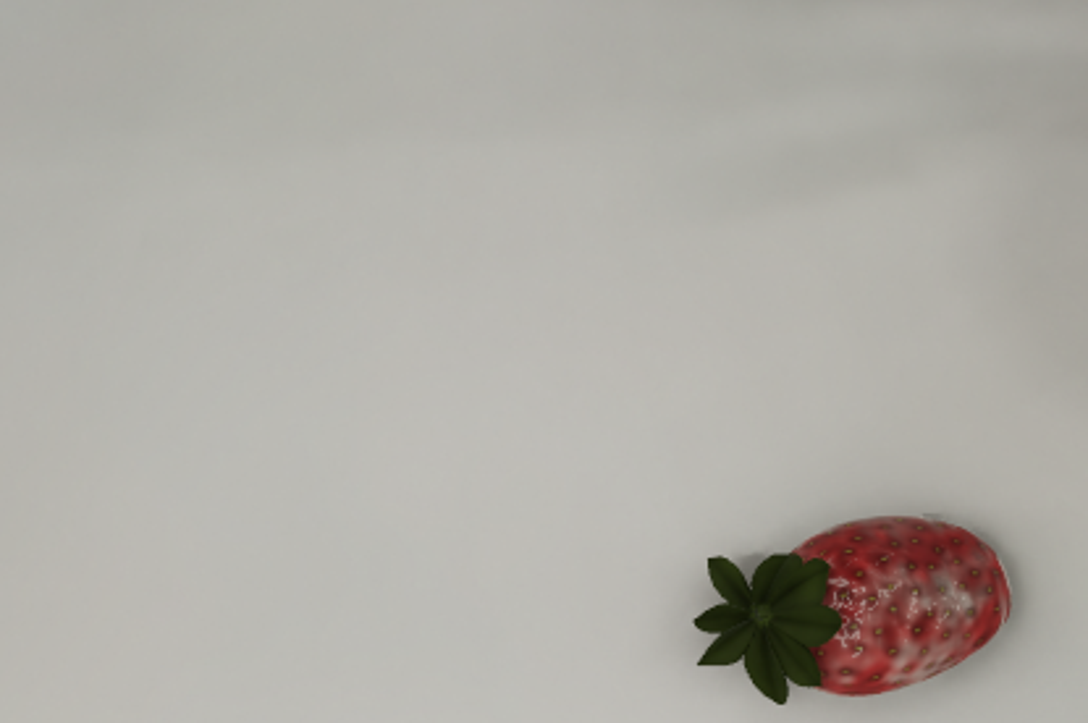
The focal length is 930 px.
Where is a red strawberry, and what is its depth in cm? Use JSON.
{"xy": [855, 572], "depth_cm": 22.3}
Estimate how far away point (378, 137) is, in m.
0.344
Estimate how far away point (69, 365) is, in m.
0.369
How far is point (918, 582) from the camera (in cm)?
22.3
